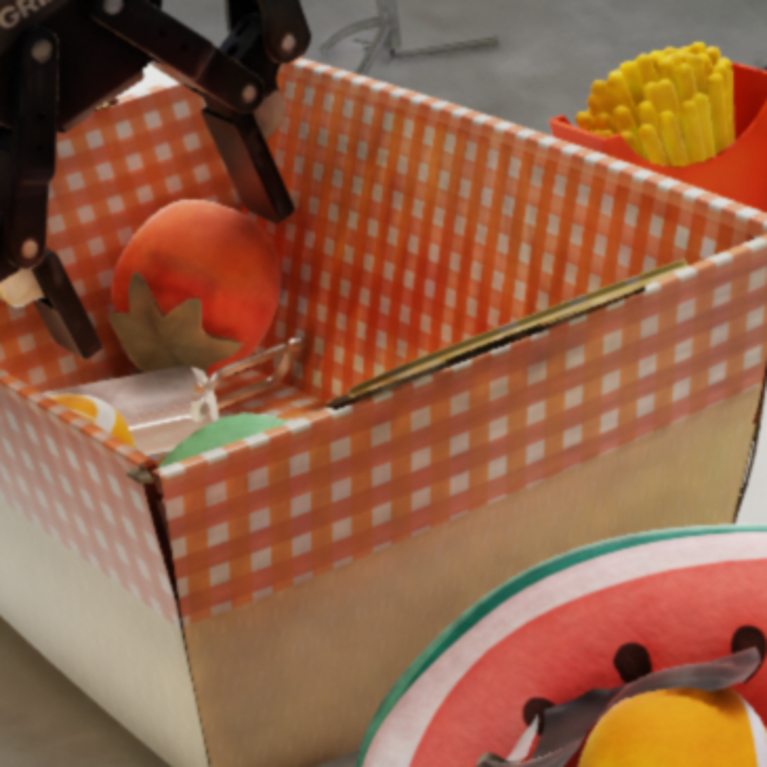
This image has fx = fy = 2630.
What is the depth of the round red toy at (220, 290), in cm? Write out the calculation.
True size ≈ 5.2 cm
Endpoints: (111, 279), (279, 296)
Size in the image = sqrt((279 - 111)^2 + (296 - 279)^2) = 169 px
Depth = focal length * true size / size in the image = 2630 * 5.2 / 169 = 80.9 cm
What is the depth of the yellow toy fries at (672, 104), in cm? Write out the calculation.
True size ≈ 4.7 cm
Endpoints: (588, 107), (733, 102)
Size in the image = sqrt((733 - 588)^2 + (107 - 102)^2) = 145 px
Depth = focal length * true size / size in the image = 2630 * 4.7 / 145 = 85.2 cm
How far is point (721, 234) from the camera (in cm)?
64.0
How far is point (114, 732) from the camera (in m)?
0.664
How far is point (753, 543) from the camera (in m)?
0.564
